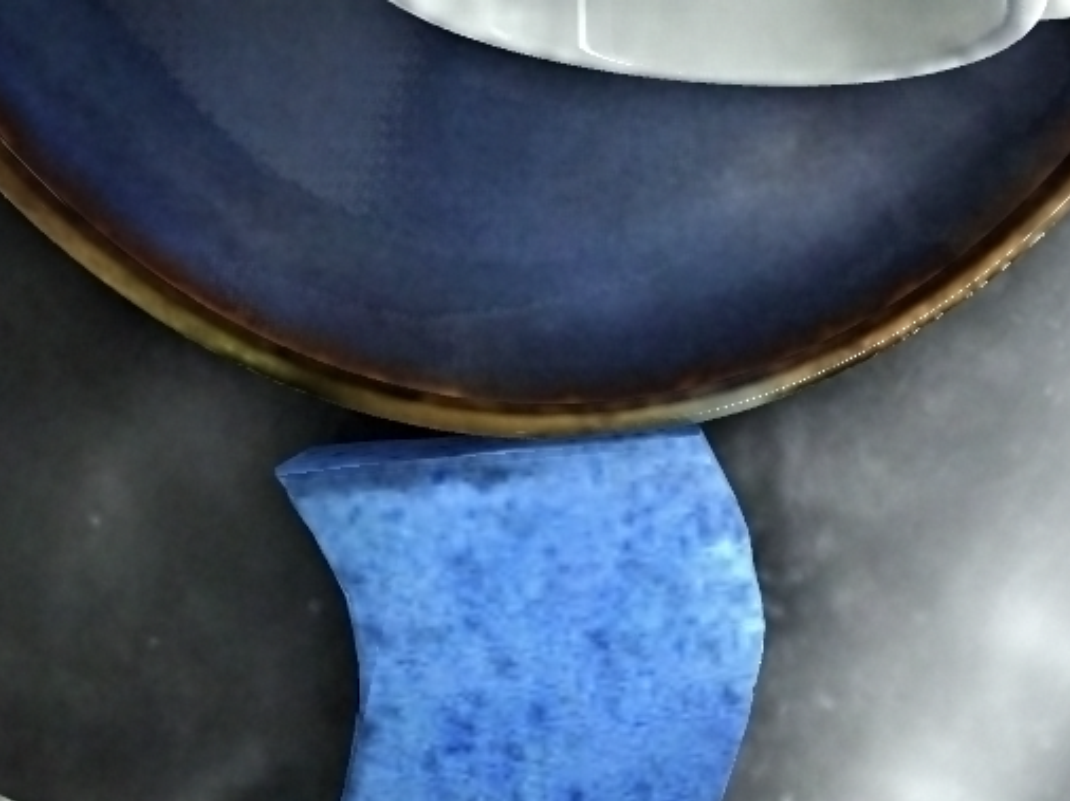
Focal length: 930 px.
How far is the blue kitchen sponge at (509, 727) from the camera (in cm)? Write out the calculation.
Physical span: about 6.7 cm
Endpoints: (353, 735), (748, 717)
Apparent span = sqrt((748 - 353)^2 + (735 - 717)^2) = 395 px
Distance = focal length * physical span / apparent span = 930 * 6.7 / 395 = 15.8 cm
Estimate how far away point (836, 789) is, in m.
0.191
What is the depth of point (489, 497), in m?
0.148
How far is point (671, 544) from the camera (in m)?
0.151
